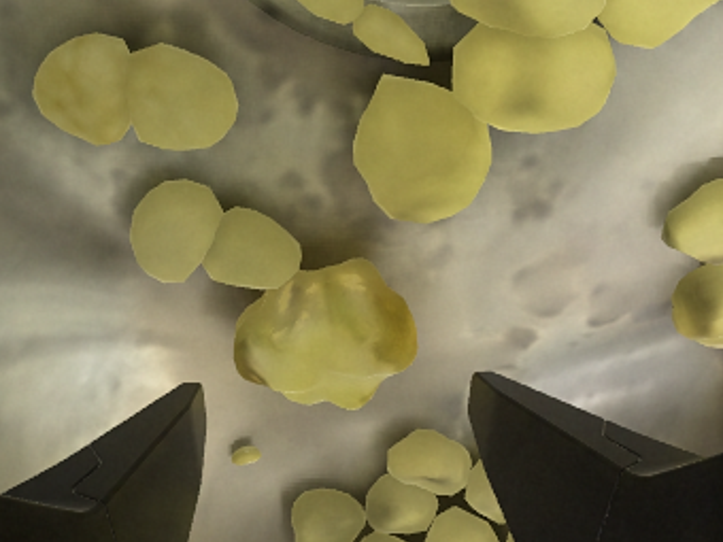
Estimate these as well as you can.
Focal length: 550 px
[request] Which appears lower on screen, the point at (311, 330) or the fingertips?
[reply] In the 2D image, the fingertips appear lower than the point at (311, 330).
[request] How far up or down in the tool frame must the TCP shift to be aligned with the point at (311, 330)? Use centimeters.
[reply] Move the gripper 1.1 cm up.
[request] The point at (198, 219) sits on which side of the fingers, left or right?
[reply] Pretty sure it's left.
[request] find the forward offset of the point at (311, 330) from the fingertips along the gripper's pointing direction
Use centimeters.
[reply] It's 1.2 cm.
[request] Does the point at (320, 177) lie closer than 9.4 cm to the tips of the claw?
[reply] Yes.
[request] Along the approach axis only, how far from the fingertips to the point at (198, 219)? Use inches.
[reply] About 0.5 in.
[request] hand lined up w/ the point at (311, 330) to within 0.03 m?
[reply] Yes.
